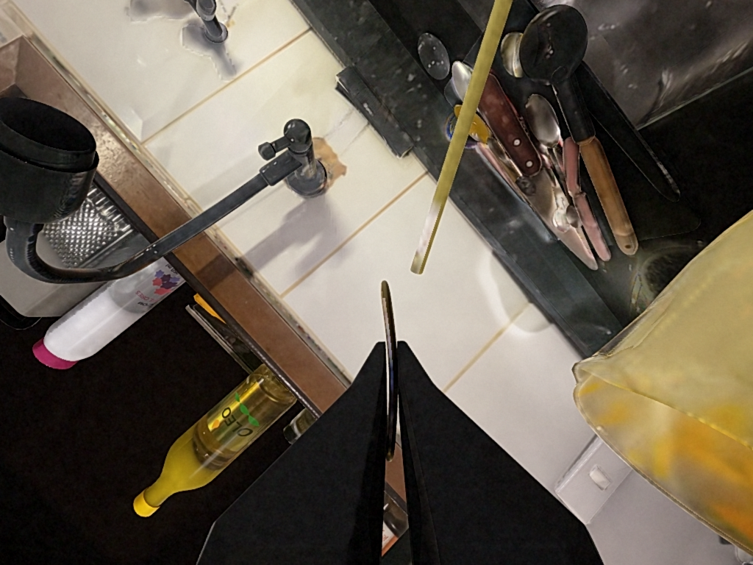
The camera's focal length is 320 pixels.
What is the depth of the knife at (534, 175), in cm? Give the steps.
True span: about 4.1 cm
Endpoints: (517, 186), (547, 168)
Apparent span = sqrt((547 - 517)^2 + (186 - 168)^2) = 35 px
Distance from the camera = focal length * true span / apparent span = 320 * 4.1 / 35 = 37.5 cm
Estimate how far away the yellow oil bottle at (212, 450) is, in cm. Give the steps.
True span: about 7.1 cm
Endpoints: (190, 427), (226, 466)
Apparent span = sqrt((226 - 190)^2 + (466 - 427)^2) = 53 px
Distance from the camera = focal length * true span / apparent span = 320 * 7.1 / 53 = 42.9 cm
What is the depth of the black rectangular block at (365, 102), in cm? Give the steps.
True span: about 13.6 cm
Endpoints: (341, 71), (406, 152)
Apparent span = sqrt((406 - 341)^2 + (152 - 71)^2) = 104 px
Distance from the camera = focal length * true span / apparent span = 320 * 13.6 / 104 = 41.8 cm
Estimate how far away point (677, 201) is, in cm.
29.4
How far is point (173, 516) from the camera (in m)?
0.651
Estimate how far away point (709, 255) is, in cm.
19.6
